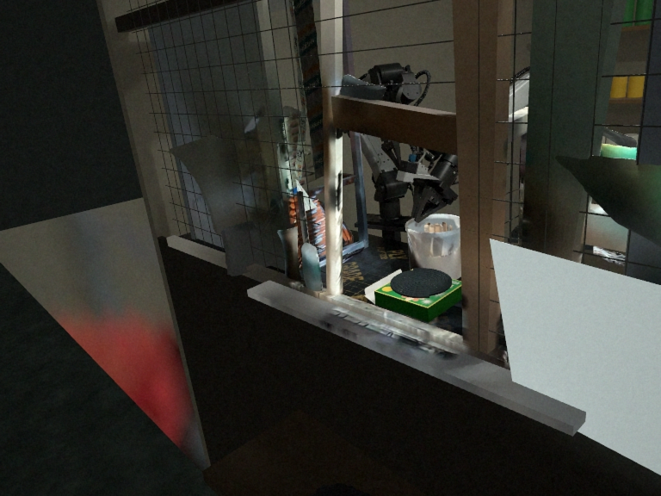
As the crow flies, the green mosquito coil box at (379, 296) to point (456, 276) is 20.4 centimeters.
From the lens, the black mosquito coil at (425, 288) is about 104.9 centimeters away.
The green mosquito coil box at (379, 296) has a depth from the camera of 106.4 centimeters.
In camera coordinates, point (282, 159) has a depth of 114.8 centimeters.
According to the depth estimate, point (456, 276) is 115.3 centimeters from the camera.
